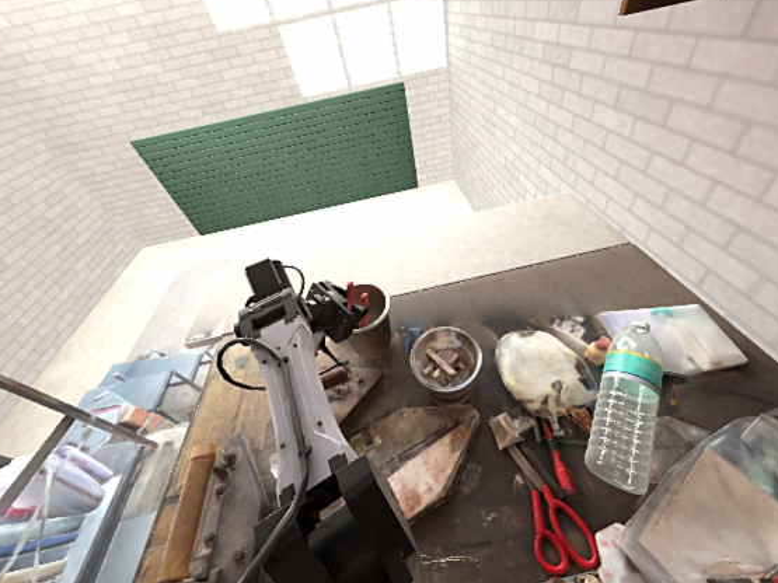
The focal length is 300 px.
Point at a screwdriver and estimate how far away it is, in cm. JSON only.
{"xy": [568, 489], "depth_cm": 47.3}
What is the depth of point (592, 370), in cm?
62.2
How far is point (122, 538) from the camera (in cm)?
120.5
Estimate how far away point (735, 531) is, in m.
0.393
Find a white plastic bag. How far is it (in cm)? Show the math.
Pixel: (546, 374)
Edges: (523, 406), (567, 347)
Size in pixels = √((567 - 523)² + (406 - 347)²) = 74 px
Physical size ≈ 14.0 cm
Distance = focal length · physical size / size in pixels = 300 · 14.0 / 74 = 56.8 cm
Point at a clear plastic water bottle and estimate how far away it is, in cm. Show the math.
Pixel: (637, 391)
Edges: (614, 486), (635, 325)
Size in pixels = √((635 - 614)² + (486 - 325)²) = 162 px
Physical size ≈ 26.7 cm
Distance = focal length · physical size / size in pixels = 300 · 26.7 / 162 = 49.4 cm
